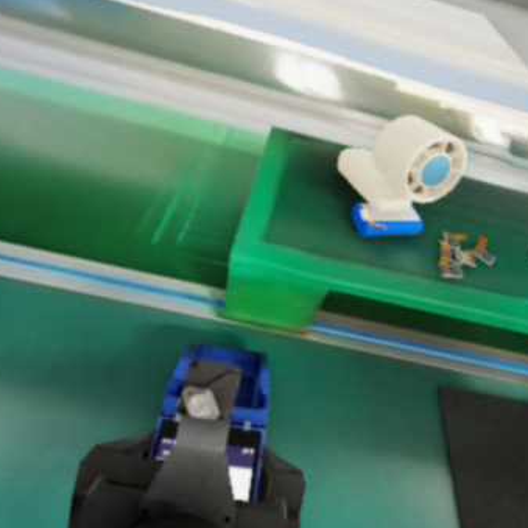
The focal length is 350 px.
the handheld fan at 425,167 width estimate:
8 centimetres
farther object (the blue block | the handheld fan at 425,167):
the blue block
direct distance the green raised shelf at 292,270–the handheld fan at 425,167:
14 centimetres
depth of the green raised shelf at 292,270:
32 centimetres
